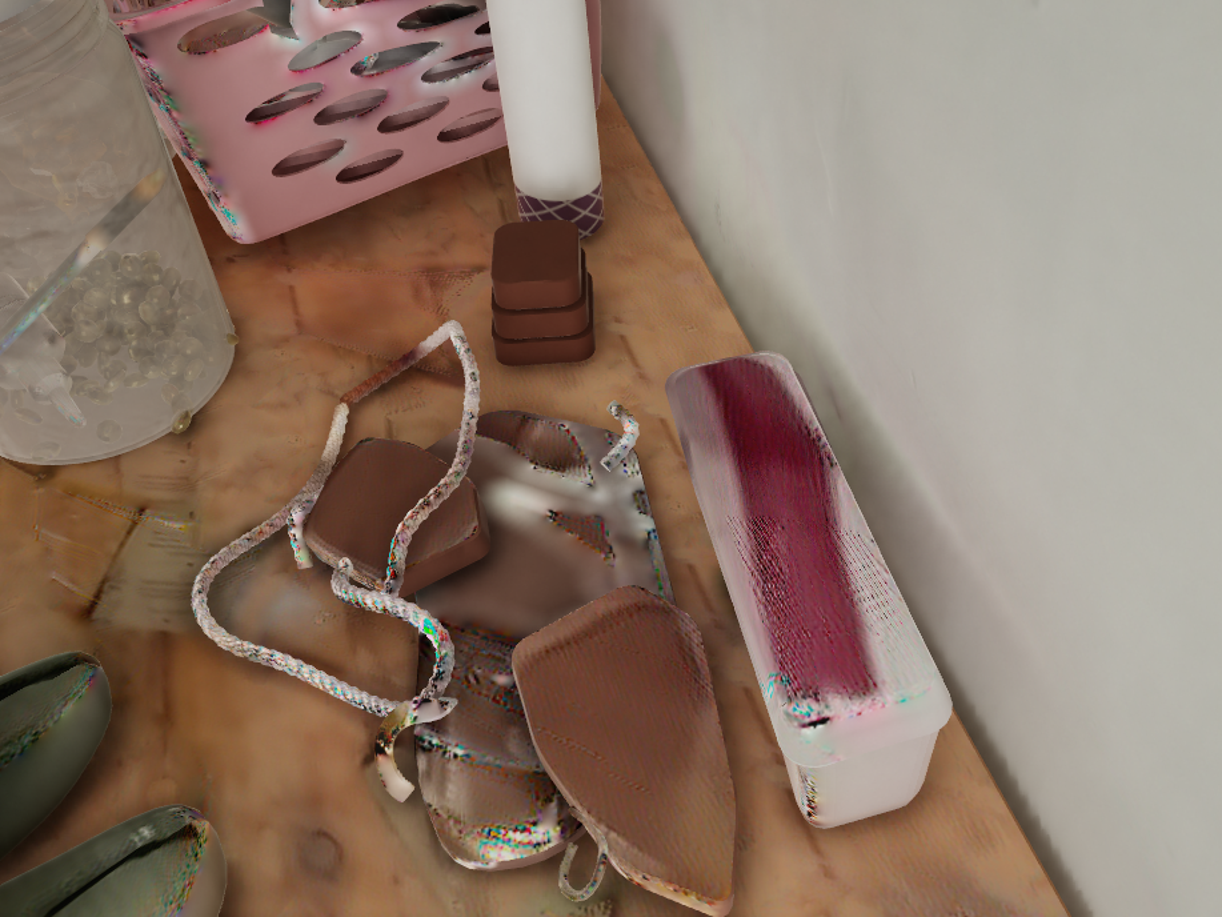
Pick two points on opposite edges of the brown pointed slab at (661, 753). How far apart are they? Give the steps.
Real size ≈ 5.9 cm
Edges: (555, 784), (724, 736)
Apparent size = sqrt((724 - 555)^2 + (784 - 736)^2) = 176 px
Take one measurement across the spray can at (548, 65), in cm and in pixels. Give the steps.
Real size ≈ 4.5 cm
Edges: (497, 69), (590, 62)
Apparent size = sqrt((590 - 497)^2 + (69 - 62)^2) = 93 px
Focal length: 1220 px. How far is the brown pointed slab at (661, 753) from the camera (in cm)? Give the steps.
Distance = focal length * real size / apparent size = 1220 * 5.9 / 176 = 40.9 cm
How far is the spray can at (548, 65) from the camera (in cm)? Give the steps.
Distance = focal length * real size / apparent size = 1220 * 4.5 / 93 = 59.0 cm
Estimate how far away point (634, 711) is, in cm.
42.4
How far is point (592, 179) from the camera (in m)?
0.631
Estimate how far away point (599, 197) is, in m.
0.644
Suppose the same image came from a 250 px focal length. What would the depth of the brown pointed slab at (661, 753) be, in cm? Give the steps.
Distance = focal length * real size / apparent size = 250 * 5.9 / 176 = 8.4 cm
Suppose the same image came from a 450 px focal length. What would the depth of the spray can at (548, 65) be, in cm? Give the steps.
Distance = focal length * real size / apparent size = 450 * 4.5 / 93 = 21.8 cm
